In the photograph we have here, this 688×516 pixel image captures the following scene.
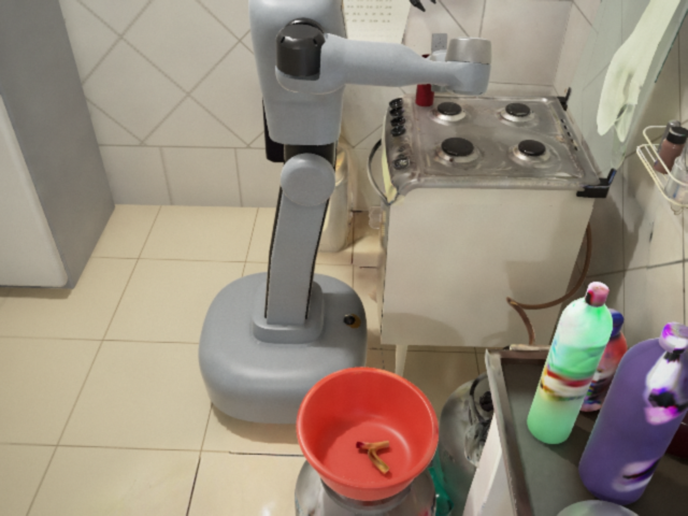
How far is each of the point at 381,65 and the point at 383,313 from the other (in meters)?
0.942

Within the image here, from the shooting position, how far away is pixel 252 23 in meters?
1.400

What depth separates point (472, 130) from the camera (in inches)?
75.50

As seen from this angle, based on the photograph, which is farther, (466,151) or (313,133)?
(466,151)

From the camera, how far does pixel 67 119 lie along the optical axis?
8.262 feet

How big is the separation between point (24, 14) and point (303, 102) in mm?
1276

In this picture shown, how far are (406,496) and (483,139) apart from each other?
102.3 centimetres

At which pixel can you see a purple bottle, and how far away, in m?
(662, 385), 0.816 m

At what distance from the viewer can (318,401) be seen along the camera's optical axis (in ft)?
4.970

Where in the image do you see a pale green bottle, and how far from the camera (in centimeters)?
(589, 321), 88.8 centimeters

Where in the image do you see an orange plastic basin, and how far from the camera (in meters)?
(407,421), 1.557 meters

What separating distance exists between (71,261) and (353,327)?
1.247 metres

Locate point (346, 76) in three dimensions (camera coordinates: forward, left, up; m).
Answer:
(1.301, -0.005, 0.370)

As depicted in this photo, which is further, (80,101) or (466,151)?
(80,101)

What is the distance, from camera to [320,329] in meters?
2.071

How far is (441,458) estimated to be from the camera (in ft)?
5.742

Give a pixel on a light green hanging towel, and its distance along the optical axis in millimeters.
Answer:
(657, 12), 1517 millimeters

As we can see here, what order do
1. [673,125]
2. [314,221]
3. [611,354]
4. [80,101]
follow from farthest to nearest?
[80,101]
[314,221]
[673,125]
[611,354]

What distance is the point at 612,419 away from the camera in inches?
35.31

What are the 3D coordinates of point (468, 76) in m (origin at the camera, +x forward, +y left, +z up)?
(1.284, -0.250, 0.365)

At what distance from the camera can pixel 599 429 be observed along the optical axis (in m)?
0.936
